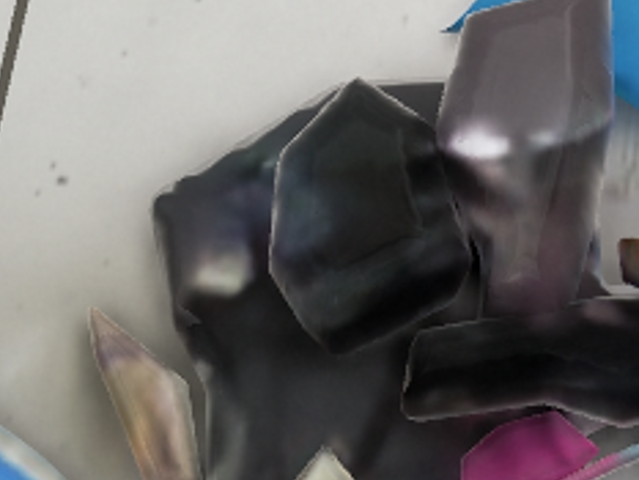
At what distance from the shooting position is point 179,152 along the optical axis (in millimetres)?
1029

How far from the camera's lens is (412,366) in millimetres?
923

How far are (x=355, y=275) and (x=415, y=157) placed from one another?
0.046 metres

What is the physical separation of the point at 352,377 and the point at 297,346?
22 mm

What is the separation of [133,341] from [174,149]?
0.263 feet

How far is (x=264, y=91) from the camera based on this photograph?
1036 millimetres

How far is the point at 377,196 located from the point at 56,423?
5.48 inches

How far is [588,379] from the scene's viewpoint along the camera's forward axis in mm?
917

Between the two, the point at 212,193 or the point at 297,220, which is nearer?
the point at 297,220

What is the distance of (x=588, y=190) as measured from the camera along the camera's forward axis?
939 millimetres

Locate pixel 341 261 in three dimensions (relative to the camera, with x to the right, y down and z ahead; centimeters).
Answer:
(0.7, 0.7, 92.8)

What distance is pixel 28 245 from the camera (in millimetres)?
1019

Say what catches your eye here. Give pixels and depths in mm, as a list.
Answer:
- black elongated bicycle component (478,374): 919 mm
- black faceted chunk (346,275): 927 mm

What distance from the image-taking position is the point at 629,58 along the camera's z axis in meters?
0.996

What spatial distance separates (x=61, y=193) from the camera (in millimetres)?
1026

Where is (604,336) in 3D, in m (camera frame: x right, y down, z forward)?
(0.088, 0.030, 0.918)
